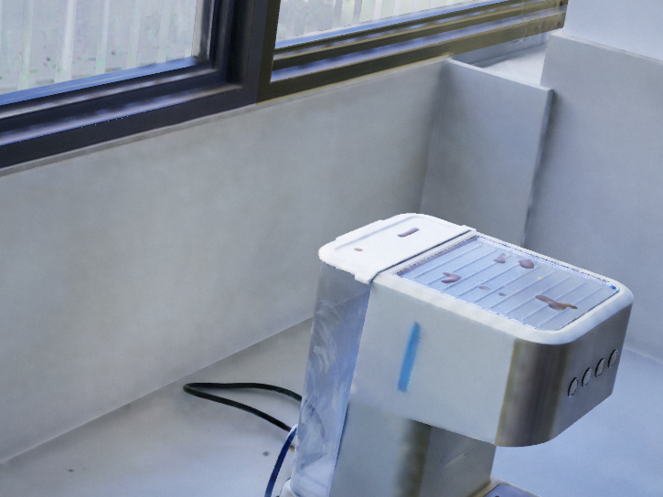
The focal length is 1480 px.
Question: Check whether the distance from the camera to the coffee machine near (x=440, y=344) exceeds 98 cm. (Y/N)
Answer: Y

Question: How far does the spot at pixel (x=562, y=306) sit from the coffee machine near (x=440, y=344)? Tell me briefly.
Answer: Approximately 11 cm.

Question: How far does the camera sit from the spot at pixel (x=528, y=259)? Tell me briefly.
Answer: Around 137 cm.

Question: depth from camera for the spot at pixel (x=385, y=327)
Tell me briefly.
Answer: It's roughly 128 cm from the lens.

Question: Please report the distance between the lens and the spot at pixel (x=361, y=449). Tell me briefly.
Answer: Close to 133 cm.

